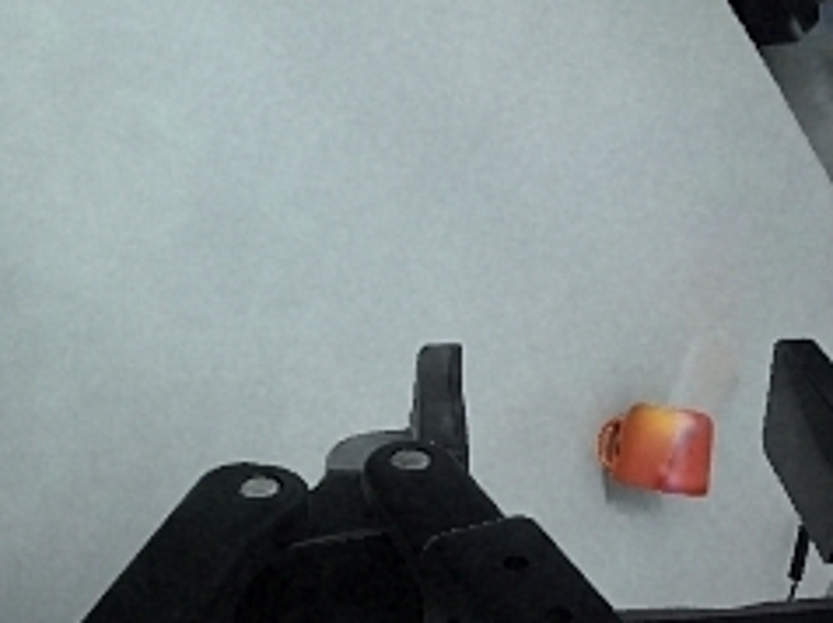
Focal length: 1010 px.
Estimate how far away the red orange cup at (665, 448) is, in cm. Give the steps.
Real size ≈ 6.5 cm
Opposite edges: (598, 439), (709, 455)
Apparent size = √((709 − 598)² + (455 − 439)²) = 112 px
Depth = focal length × real size / apparent size = 1010 × 6.5 / 112 = 58.6 cm
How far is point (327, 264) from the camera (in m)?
0.436
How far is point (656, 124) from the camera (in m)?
0.552
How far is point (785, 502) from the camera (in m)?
0.725
